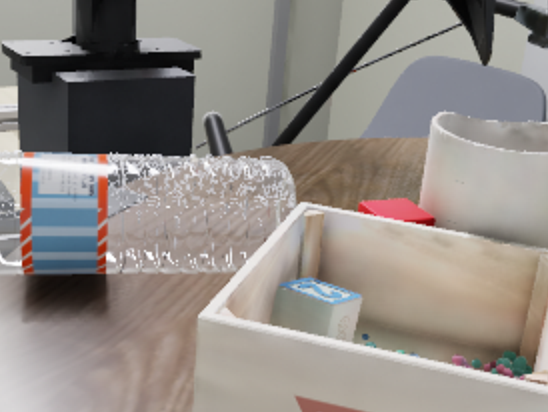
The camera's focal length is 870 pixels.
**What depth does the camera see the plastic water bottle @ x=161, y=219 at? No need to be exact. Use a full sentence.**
In this image, the depth of the plastic water bottle @ x=161, y=219 is roughly 45 cm.

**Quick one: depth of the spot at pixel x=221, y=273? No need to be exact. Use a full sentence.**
Seen from the camera, the spot at pixel x=221, y=273 lies at a depth of 49 cm.

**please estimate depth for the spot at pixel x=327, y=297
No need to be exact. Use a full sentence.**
The range from the camera to the spot at pixel x=327, y=297 is 39 cm.

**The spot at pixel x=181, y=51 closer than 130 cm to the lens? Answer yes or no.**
yes

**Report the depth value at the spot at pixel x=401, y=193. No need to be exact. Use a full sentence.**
The spot at pixel x=401, y=193 lies at roughly 64 cm from the camera.

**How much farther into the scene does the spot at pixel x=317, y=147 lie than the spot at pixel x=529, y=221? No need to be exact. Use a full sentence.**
The spot at pixel x=317, y=147 sits deeper in the scene than the spot at pixel x=529, y=221, by 32 cm.

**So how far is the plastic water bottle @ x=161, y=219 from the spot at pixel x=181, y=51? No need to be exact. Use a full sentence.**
The real-world distance between the plastic water bottle @ x=161, y=219 and the spot at pixel x=181, y=51 is approximately 55 cm.

